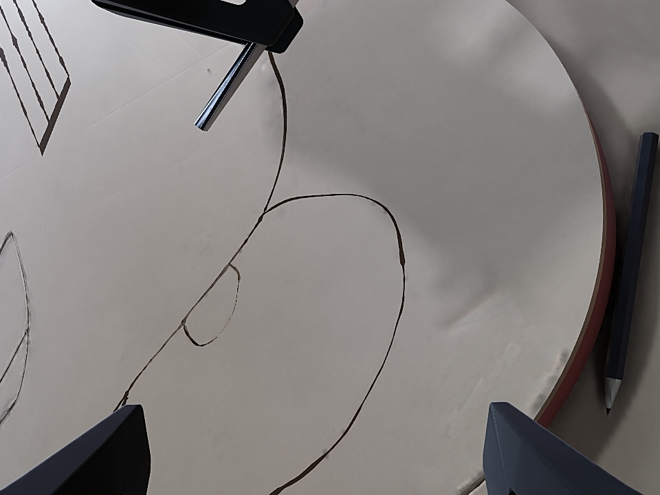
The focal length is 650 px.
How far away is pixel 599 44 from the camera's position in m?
0.292

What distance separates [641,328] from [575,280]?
3.6 centimetres

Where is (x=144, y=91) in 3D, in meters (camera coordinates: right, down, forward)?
(-0.125, -0.105, 0.435)

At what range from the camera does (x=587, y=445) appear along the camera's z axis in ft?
0.843

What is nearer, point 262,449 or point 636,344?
point 636,344

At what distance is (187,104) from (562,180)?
243 mm

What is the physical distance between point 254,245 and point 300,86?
9.0 centimetres

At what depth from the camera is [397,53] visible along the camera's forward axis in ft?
1.049

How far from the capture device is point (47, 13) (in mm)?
543

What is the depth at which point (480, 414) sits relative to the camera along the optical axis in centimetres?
25.5

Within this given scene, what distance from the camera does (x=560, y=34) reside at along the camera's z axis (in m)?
0.304

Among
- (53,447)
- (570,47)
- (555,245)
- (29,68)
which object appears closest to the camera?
(555,245)

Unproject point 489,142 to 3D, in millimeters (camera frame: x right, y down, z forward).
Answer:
(69, -45, 280)

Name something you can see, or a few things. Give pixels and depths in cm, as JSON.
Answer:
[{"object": "black pencil", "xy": [617, 360], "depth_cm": 25.2}]

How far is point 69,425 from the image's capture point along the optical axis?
0.398 m

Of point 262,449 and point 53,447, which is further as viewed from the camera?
point 53,447

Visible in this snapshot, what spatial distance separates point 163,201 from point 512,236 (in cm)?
22.2

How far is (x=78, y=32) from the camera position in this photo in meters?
0.506
